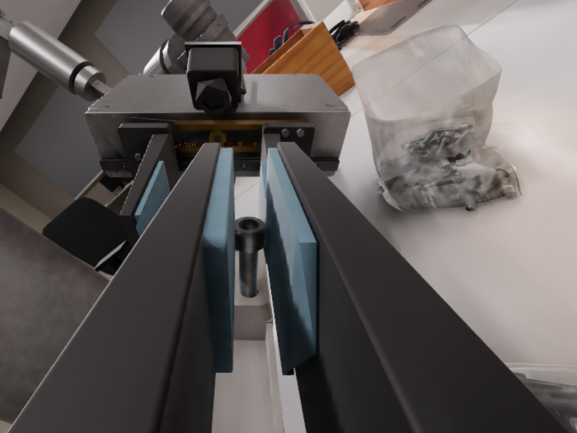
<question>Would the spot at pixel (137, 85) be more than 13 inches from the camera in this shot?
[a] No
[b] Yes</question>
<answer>[a]</answer>
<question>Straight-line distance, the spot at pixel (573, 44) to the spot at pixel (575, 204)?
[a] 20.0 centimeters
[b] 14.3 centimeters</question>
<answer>[a]</answer>
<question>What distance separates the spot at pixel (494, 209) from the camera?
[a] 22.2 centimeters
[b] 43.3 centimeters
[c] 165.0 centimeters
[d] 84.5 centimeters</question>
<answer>[a]</answer>
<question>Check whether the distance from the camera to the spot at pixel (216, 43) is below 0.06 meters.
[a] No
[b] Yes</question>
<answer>[a]</answer>
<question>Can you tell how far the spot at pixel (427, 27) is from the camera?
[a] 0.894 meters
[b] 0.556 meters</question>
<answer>[b]</answer>
